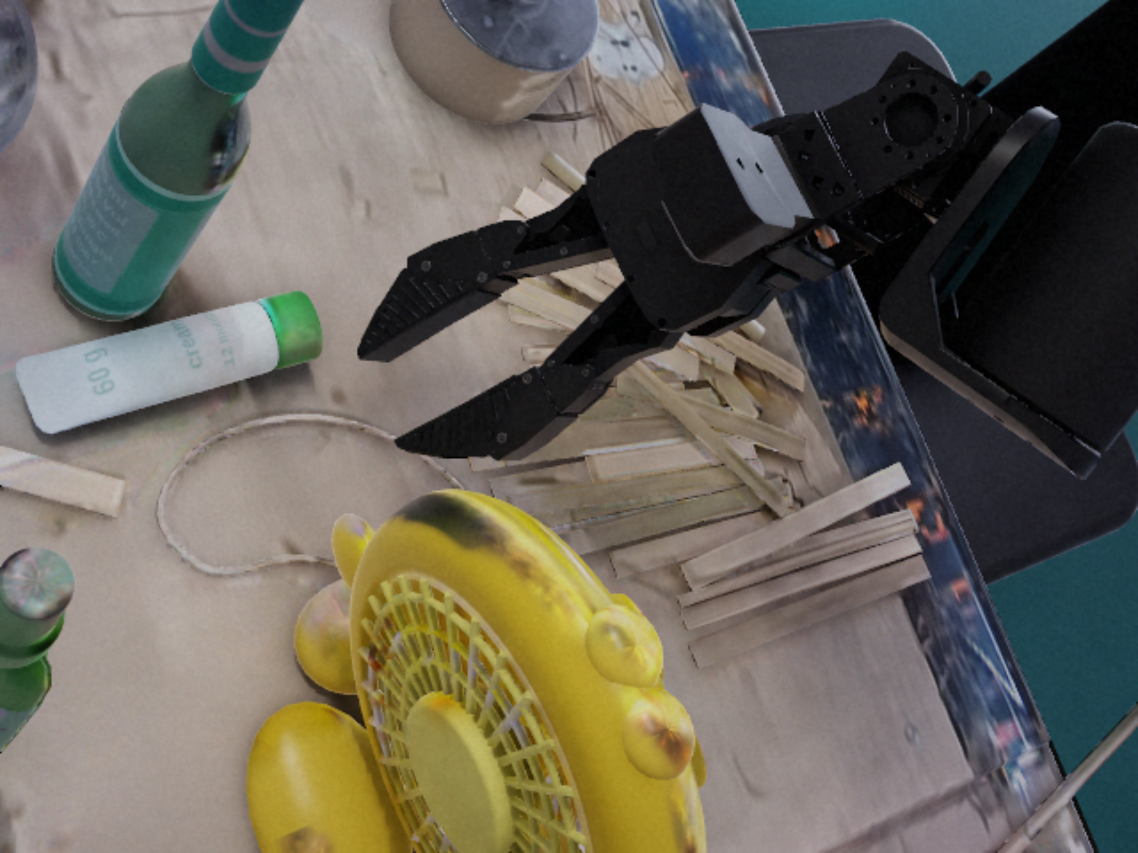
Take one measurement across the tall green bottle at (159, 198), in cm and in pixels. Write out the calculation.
Actual span ≈ 4.9 cm
Opposite edges: (96, 161), (204, 225)
Span in pixels = √((204 − 96)² + (225 − 161)²) = 126 px
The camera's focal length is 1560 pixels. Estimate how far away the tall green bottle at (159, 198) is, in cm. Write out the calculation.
Distance from the camera = focal length × actual span / span in pixels = 1560 × 4.9 / 126 = 60.7 cm
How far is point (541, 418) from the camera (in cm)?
66.0
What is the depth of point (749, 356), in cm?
87.3
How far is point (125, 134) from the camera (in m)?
0.591
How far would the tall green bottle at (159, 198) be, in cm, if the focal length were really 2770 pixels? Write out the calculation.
Distance from the camera = focal length × actual span / span in pixels = 2770 × 4.9 / 126 = 107.7 cm
